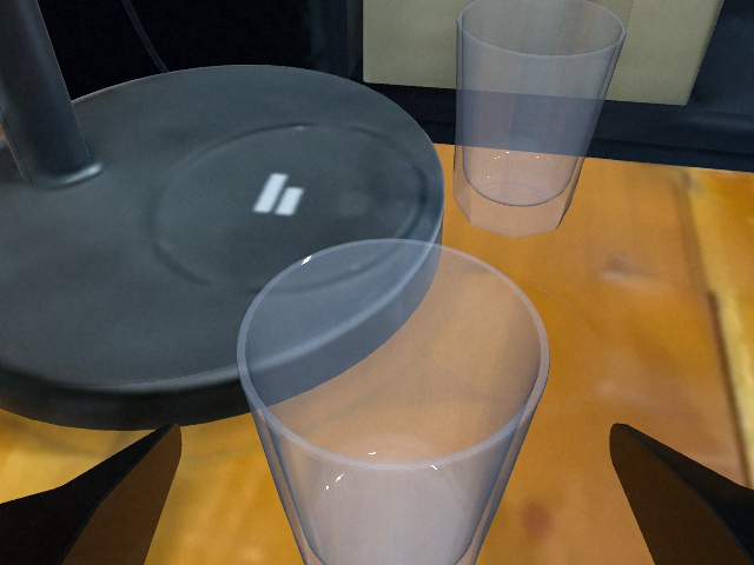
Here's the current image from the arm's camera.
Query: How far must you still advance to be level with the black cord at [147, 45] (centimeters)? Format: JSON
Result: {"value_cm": 16.5}
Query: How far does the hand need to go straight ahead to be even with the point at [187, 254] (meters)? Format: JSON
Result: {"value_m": 0.081}
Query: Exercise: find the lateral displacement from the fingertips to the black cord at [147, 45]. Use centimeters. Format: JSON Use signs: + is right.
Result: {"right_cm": -9.0}
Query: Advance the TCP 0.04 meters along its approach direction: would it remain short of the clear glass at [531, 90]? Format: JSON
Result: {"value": true}
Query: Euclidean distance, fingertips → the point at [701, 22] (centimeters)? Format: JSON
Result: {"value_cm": 26.1}
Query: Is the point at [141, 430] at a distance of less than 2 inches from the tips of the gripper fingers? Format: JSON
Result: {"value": false}
